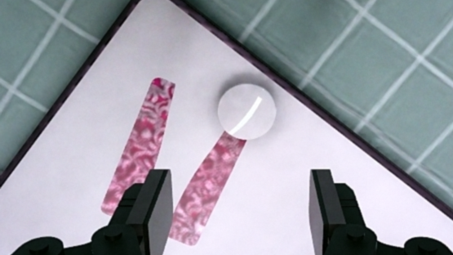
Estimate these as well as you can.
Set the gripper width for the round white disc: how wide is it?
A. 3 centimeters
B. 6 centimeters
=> A
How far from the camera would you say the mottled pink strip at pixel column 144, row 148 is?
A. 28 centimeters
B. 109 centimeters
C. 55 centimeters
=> A
